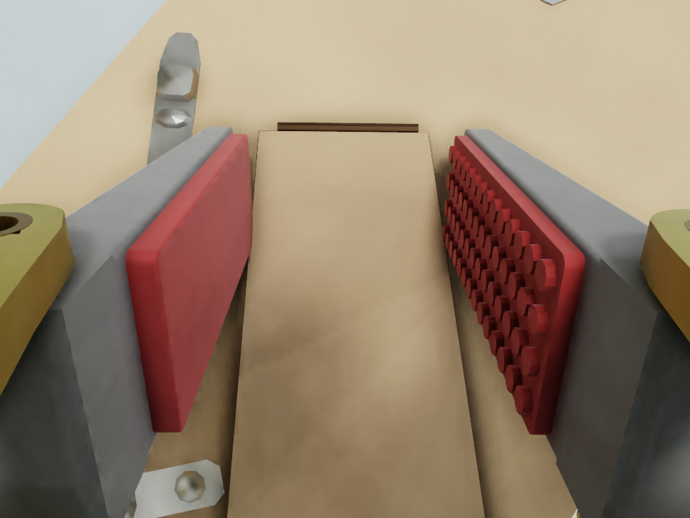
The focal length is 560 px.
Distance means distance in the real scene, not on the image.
Pixel column 596, row 99 and pixel column 640, row 26 sit about 20 mm from each other.
The camera sees pixel column 673, row 25 at a depth of 121 mm.
Relative to the camera, pixel column 640, row 26 sits at a depth of 121 mm.
The estimated depth of pixel column 251, row 368 from the camera is 104 mm.
distance from pixel column 251, row 368 to pixel column 673, row 25 is roughly 113 mm
As the crow flies, pixel column 112, row 339 to pixel column 402, row 277 is 66 mm.
Pixel column 43, row 203 has a depth from the camera of 114 mm.
